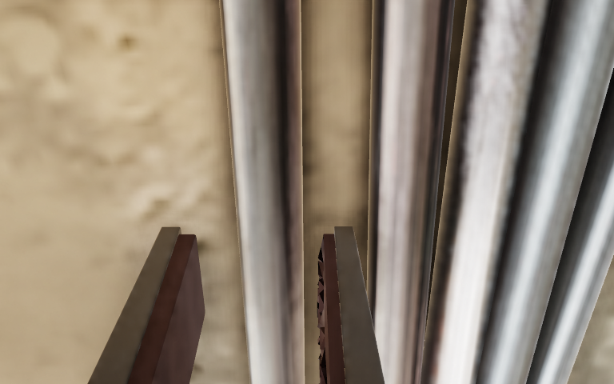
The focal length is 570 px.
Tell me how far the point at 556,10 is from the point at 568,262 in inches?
1.91

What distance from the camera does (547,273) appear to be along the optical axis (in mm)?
105

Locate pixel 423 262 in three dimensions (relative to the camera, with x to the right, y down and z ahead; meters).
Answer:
(0.022, 0.013, 0.105)

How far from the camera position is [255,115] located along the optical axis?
0.09 m

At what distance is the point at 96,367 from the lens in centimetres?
7.5

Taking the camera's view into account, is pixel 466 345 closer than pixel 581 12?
No

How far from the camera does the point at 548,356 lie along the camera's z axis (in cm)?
11.9

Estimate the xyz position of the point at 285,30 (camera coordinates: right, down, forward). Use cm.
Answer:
(-0.3, -2.4, 8.4)

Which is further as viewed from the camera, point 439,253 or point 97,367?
point 439,253

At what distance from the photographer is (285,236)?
0.334 ft

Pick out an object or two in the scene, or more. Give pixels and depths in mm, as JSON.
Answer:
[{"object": "silver metal rod", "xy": [273, 158], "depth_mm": 93}]

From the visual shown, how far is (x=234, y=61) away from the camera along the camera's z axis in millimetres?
86

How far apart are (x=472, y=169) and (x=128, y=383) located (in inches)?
2.45

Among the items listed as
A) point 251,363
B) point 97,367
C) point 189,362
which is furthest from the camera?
point 251,363

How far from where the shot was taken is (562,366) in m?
0.12

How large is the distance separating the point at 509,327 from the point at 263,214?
54 millimetres

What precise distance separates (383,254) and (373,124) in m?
0.03

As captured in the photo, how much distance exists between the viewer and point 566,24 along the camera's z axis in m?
0.08
